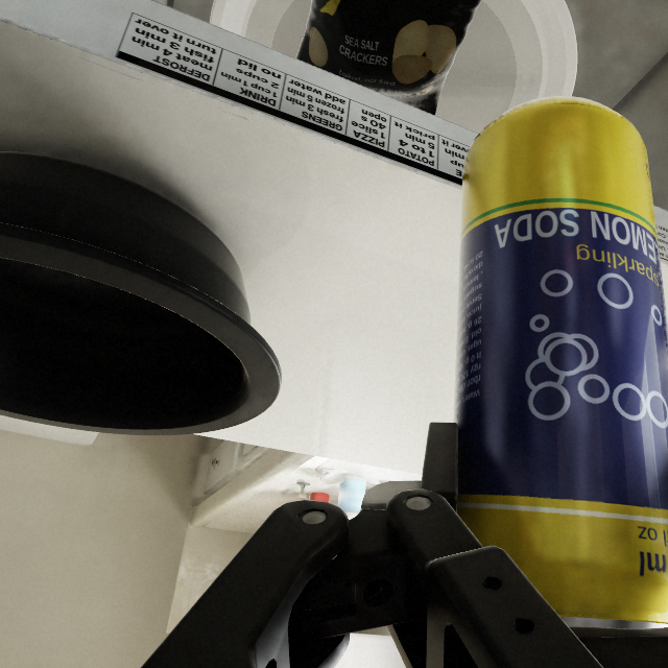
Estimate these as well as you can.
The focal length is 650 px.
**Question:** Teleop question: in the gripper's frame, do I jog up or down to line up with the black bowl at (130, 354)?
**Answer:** down

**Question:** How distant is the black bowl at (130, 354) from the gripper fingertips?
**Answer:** 26.4 cm

